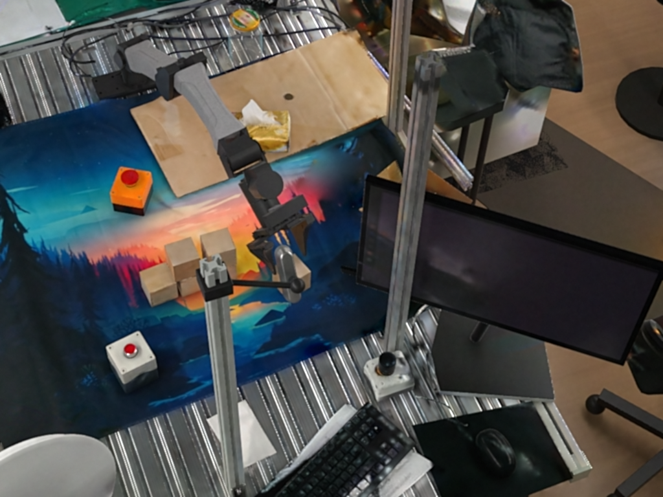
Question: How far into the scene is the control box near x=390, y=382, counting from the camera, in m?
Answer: 2.45m

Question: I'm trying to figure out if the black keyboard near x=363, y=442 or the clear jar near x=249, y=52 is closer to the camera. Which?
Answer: The black keyboard

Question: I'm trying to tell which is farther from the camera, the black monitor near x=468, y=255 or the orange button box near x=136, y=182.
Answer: The orange button box

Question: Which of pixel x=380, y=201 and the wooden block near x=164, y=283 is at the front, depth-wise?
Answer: Pixel x=380, y=201

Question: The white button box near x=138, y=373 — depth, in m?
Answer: 2.44m

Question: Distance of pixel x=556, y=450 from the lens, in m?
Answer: 2.43m

